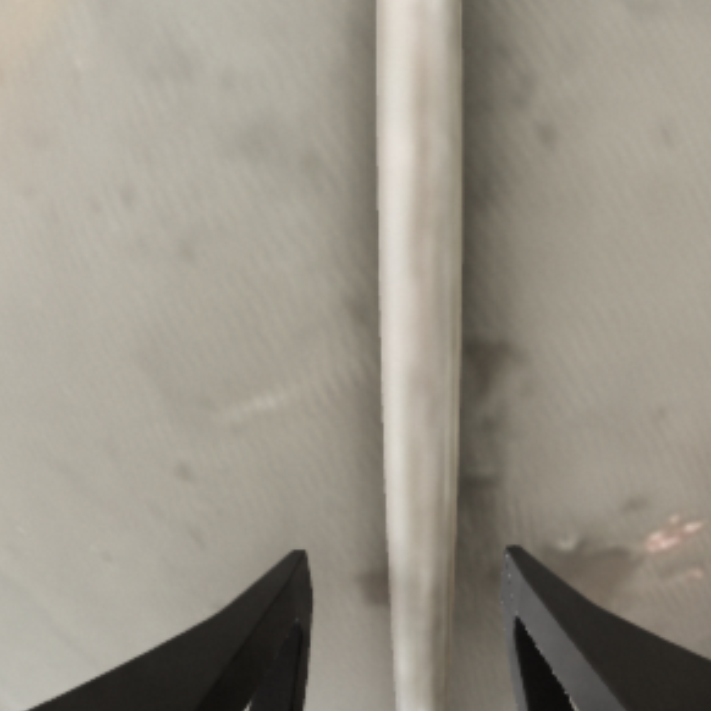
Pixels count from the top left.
(1) At what distance from the camera does pixel 475,516 appear (cm)?
Solution: approximately 12.1 centimeters
(2) pixel 274,362 further than 6 centimeters from cam
True or false?
Solution: true
(3) I need to know which of pixel 64,76 and pixel 621,553 is farther from the camera.
Solution: pixel 621,553
(4) What distance separates pixel 475,516 from pixel 621,553 (cm)?
Solution: approximately 4.1 centimeters
